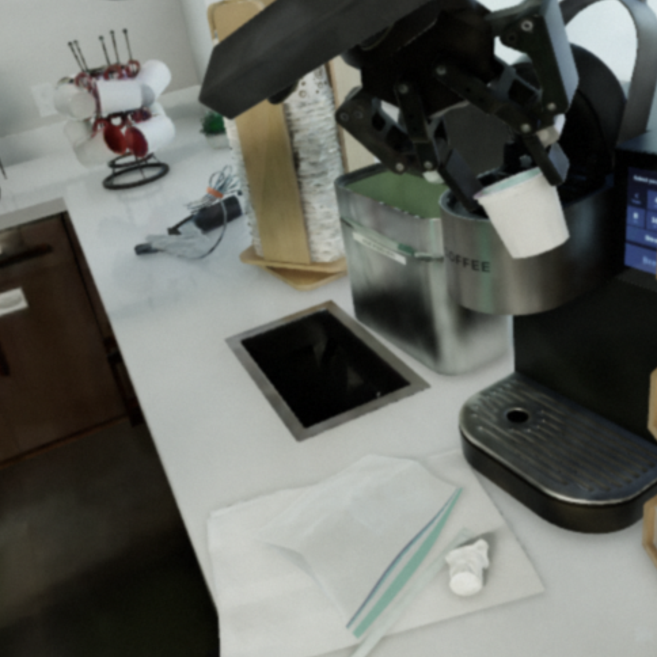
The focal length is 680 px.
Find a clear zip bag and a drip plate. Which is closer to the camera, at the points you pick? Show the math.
Clear zip bag: pixel (386, 513), depth ~ 63.5 cm
Drip plate: pixel (515, 410), depth ~ 72.3 cm
Compare the depths: 63.5 < 72.3
Answer: clear zip bag
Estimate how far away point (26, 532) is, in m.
2.012
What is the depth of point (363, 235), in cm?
91.4
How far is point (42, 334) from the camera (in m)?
2.124
